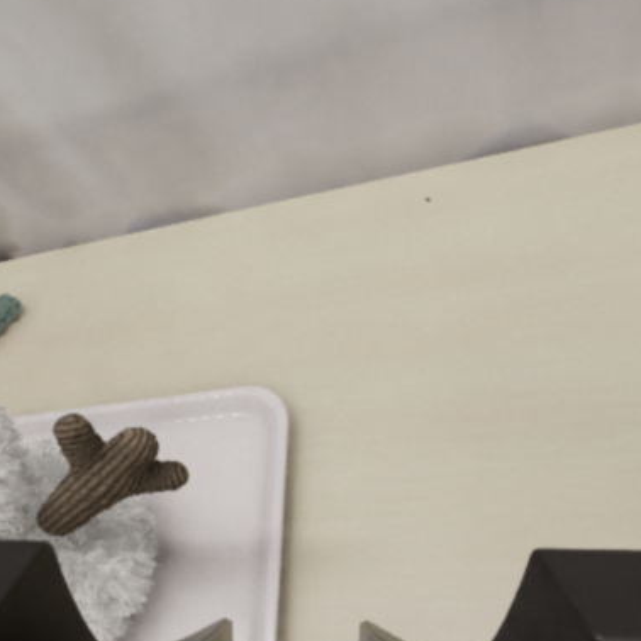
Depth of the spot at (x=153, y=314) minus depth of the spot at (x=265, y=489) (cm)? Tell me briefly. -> Roughly 13.4 cm farther from the camera.
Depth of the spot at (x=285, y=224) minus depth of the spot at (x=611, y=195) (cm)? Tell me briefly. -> Roughly 7.8 cm farther from the camera.
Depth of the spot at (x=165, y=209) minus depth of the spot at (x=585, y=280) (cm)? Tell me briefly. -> Roughly 19.9 cm farther from the camera.
